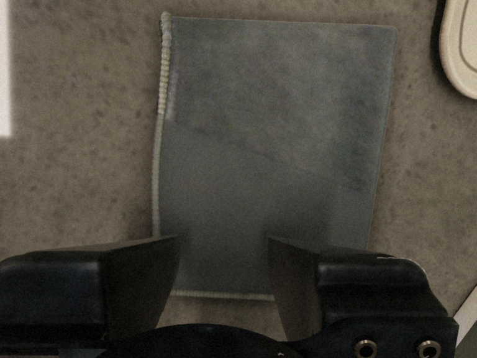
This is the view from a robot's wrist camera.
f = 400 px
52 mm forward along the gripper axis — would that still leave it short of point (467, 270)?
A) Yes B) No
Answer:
A)
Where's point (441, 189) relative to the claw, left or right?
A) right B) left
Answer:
A)
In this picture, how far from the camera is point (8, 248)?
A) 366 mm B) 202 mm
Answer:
B)
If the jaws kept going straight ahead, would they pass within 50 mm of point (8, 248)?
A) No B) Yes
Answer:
A)
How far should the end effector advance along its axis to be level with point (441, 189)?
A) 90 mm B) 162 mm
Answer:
A)
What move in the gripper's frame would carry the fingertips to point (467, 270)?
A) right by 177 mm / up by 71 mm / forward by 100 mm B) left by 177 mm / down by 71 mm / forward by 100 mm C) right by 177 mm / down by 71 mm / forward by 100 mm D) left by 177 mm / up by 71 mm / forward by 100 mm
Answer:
C)
